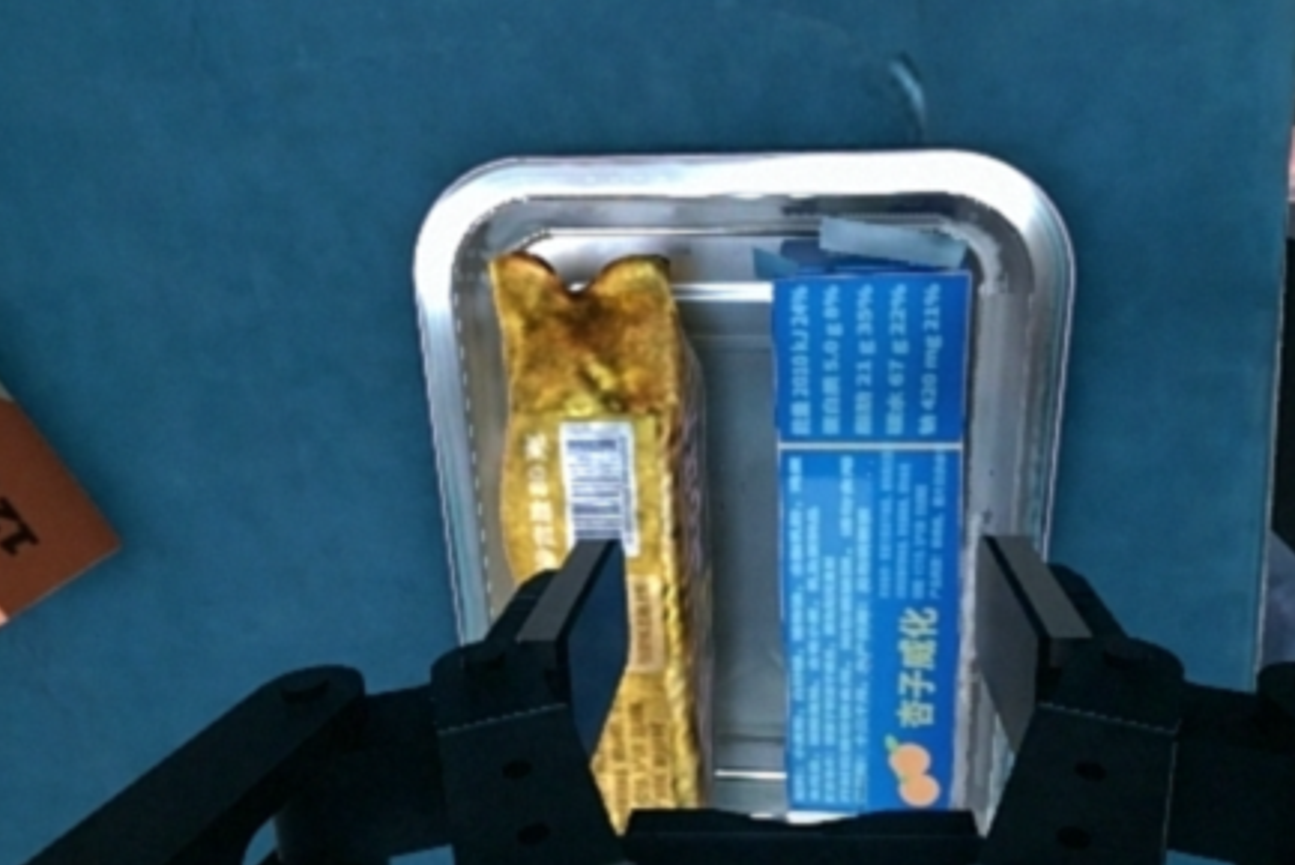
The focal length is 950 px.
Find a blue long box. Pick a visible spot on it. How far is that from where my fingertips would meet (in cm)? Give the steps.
Where the fingertips would meet: at (799, 599), depth: about 15.2 cm
Blue long box: at (868, 680), depth: about 26.4 cm
Ahead = object depth - fingertip depth = 26.4 - 15.2 = 11.2 cm
Right of the fingertips: about 2.5 cm
Down from the fingertips: about 4.3 cm
Distance = sqrt(ahead^2 + right^2 + down^2) = sqrt(11.2^2 + 2.5^2 + 4.3^2) = 12.3 cm
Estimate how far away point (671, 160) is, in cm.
26.0
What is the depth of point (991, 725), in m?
0.310
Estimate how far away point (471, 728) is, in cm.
8.8
